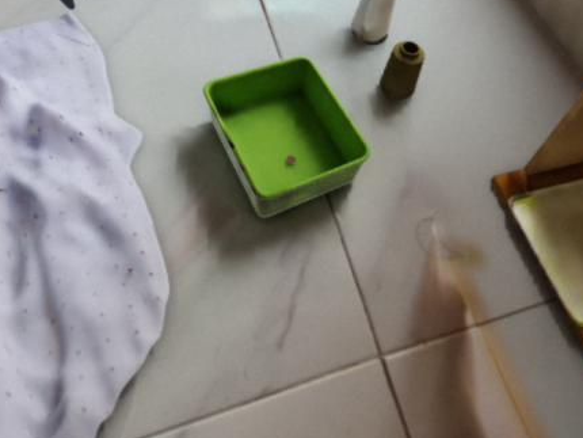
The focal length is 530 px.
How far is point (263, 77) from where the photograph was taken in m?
0.569

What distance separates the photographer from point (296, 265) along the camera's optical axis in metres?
0.520

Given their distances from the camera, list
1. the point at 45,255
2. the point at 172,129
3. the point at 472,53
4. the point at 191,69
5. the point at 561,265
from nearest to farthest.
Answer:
1. the point at 45,255
2. the point at 561,265
3. the point at 172,129
4. the point at 191,69
5. the point at 472,53

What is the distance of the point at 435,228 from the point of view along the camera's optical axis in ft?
1.794

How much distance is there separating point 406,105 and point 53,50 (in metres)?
0.402

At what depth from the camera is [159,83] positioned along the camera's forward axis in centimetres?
60.3

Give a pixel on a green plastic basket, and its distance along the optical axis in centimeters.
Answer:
[259, 96], 59.1 centimeters

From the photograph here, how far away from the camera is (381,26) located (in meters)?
0.632

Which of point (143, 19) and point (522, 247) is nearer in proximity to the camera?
point (522, 247)

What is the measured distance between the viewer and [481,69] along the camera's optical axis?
65.6 cm

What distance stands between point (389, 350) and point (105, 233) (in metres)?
0.270

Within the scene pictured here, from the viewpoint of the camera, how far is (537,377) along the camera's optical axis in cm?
48.9

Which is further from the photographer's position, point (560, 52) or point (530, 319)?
point (560, 52)

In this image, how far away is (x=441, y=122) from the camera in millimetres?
610

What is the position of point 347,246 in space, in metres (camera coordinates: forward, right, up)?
(0.532, 0.057, -0.022)

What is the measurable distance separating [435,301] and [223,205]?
0.733 feet

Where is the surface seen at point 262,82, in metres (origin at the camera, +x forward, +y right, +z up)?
(0.573, -0.032, 0.152)

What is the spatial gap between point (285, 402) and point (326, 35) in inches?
16.73
